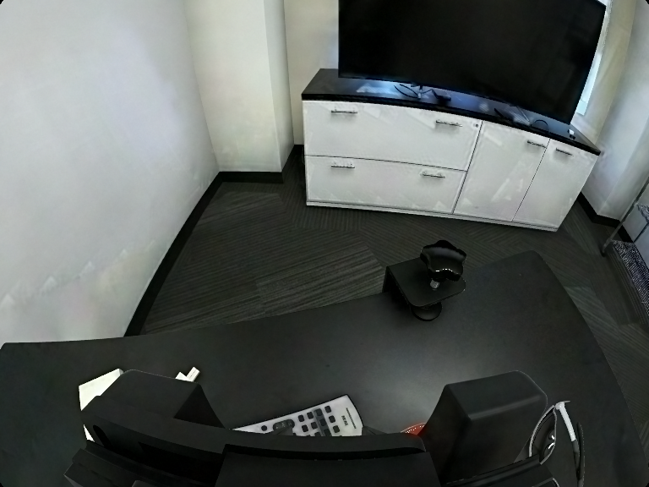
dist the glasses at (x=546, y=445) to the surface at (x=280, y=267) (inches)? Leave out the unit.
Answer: 52.5
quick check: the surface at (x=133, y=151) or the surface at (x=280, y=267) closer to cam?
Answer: surface at (x=133, y=151)
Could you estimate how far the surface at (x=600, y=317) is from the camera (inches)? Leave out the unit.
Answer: 42.0
